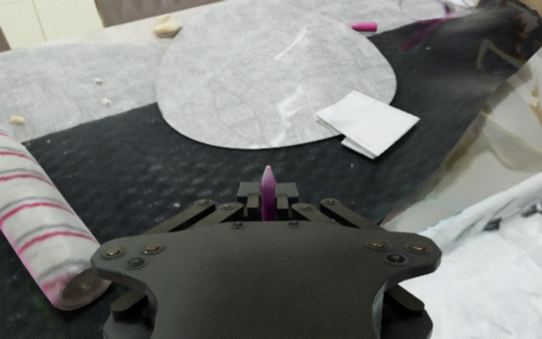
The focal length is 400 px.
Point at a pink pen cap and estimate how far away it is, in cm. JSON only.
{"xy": [358, 25], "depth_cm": 64.7}
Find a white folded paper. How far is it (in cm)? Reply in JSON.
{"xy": [358, 110], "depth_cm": 49.7}
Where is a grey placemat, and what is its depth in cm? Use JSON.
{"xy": [30, 86], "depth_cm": 55.4}
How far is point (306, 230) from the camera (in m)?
0.12
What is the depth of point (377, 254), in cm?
10.1
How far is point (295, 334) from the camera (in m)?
0.07
